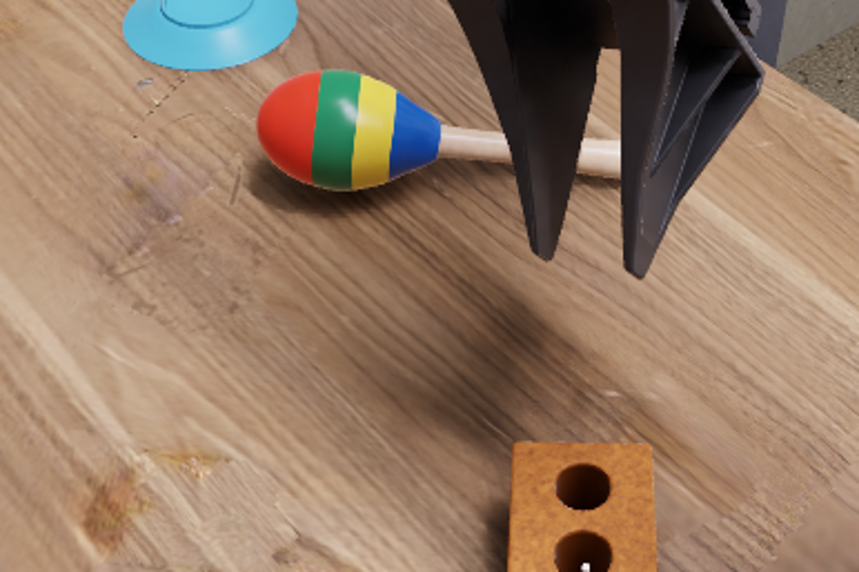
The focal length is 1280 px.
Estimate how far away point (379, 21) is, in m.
0.725
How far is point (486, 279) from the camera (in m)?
0.589
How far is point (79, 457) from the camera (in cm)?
51.6
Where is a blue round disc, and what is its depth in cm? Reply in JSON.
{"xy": [248, 27], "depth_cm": 70.2}
